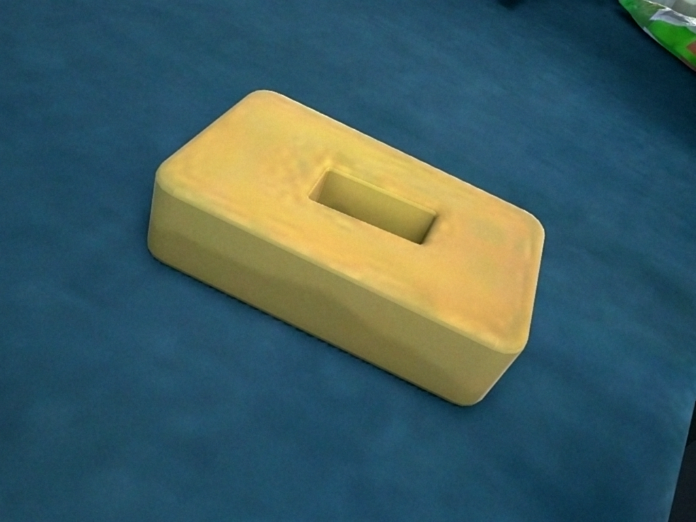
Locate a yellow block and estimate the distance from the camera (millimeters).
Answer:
(291,240), 161 millimeters

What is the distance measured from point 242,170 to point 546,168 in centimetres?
18.6

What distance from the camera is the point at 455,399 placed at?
0.572 feet

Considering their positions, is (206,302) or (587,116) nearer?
(206,302)

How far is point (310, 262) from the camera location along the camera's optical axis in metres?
0.16

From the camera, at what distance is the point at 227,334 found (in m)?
0.17

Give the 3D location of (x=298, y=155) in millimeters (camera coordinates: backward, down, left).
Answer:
(-190, -33, 16)

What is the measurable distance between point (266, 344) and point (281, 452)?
33mm

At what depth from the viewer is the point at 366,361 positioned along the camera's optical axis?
17.8 centimetres

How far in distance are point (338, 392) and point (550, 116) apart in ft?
0.84

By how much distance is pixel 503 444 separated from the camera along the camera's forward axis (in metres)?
0.17

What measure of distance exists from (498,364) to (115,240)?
4.62 inches

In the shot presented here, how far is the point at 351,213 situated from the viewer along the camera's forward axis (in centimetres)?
20.3

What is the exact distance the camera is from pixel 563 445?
179 millimetres

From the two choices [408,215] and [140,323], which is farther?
[408,215]

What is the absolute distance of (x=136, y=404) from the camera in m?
0.15

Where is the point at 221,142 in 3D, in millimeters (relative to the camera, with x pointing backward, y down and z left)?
(-182, -36, 38)

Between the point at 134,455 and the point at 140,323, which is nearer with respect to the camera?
the point at 134,455
